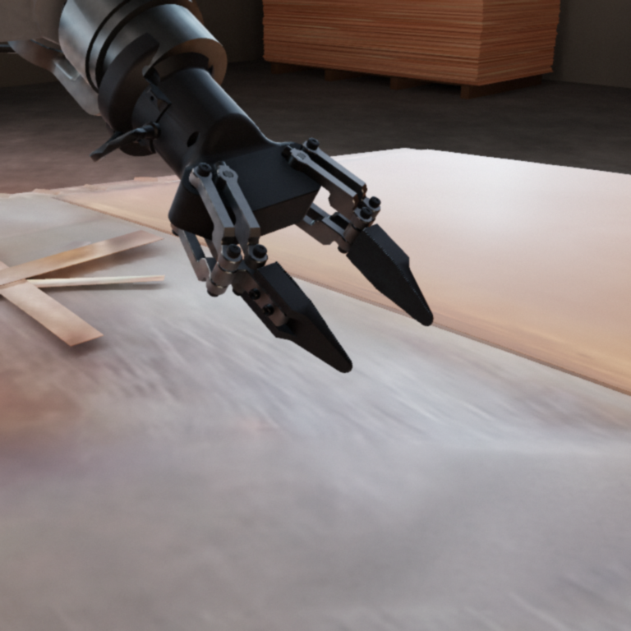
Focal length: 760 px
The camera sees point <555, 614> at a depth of 12.8 inches.
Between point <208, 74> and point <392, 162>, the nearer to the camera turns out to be point <208, 74>.
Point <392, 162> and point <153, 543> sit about 41.0 inches from each other.
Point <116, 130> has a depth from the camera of 16.1 inches.
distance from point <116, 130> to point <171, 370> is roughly 7.0 inches
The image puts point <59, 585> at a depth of 13.4 inches.
